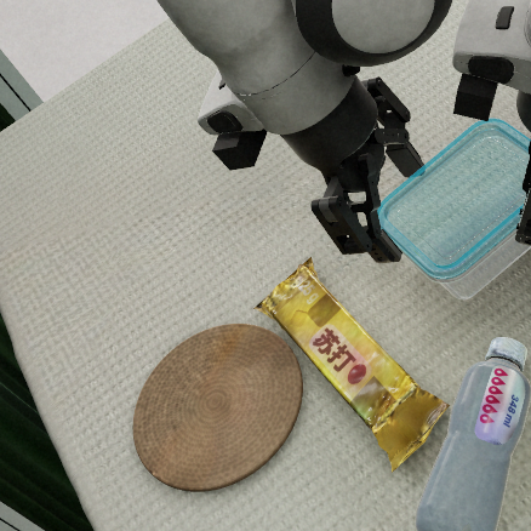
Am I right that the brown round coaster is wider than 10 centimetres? yep
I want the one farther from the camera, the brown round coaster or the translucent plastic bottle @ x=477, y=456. brown round coaster
